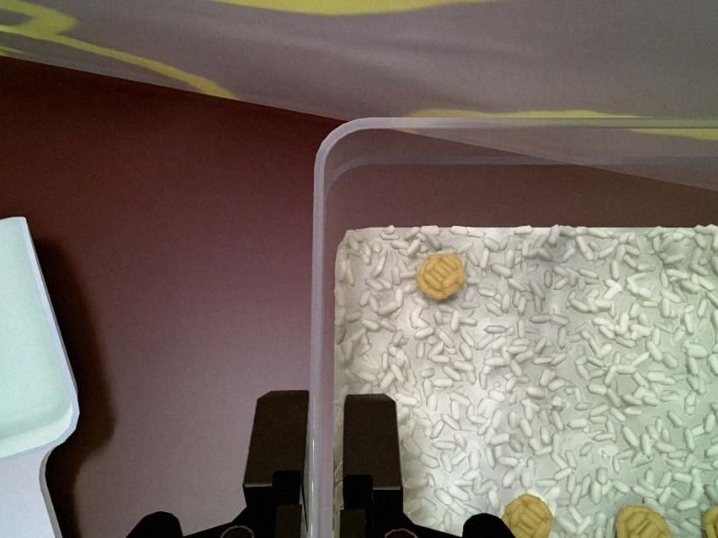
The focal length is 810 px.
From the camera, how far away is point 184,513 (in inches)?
10.44

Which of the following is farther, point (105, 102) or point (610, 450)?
point (105, 102)

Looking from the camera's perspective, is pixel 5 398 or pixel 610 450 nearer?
pixel 610 450

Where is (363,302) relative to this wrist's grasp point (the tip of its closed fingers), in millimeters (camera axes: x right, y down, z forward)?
(6, -16, 37)

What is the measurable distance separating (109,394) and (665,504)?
0.19m

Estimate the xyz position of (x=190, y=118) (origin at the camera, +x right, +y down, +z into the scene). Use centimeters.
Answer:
(-6.6, -5.9, 31.6)

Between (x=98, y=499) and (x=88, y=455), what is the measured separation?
0.01 metres

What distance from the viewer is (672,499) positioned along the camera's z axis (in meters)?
0.16

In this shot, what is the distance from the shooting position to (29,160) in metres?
0.31

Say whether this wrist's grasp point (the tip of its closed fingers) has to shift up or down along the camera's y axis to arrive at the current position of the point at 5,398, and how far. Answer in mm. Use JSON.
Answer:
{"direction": "down", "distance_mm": 22}

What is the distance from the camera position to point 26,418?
274 mm

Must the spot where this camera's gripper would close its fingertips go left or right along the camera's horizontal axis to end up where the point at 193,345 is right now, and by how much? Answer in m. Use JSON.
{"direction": "left", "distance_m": 0.054}

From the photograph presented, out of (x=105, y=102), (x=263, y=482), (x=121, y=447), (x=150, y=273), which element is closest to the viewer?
(x=263, y=482)

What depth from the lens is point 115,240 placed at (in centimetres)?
29.9

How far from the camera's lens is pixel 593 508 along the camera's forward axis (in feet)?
0.52

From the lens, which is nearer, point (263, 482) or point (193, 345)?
point (263, 482)

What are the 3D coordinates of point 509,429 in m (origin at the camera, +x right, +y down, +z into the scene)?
(0.031, 0.033, 0.165)

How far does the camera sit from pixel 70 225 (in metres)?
0.30

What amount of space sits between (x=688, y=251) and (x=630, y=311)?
2.1 centimetres

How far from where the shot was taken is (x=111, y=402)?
278 mm

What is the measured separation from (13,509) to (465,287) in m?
0.16

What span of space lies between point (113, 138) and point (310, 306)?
104 millimetres

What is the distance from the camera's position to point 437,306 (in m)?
0.17

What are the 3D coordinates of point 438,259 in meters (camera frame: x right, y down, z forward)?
(0.017, -0.002, 0.169)

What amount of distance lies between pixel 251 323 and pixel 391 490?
18.1 centimetres

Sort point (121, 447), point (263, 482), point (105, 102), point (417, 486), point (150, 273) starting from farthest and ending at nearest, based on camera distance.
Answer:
point (105, 102), point (150, 273), point (121, 447), point (417, 486), point (263, 482)

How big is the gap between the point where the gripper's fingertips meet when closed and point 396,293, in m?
0.04
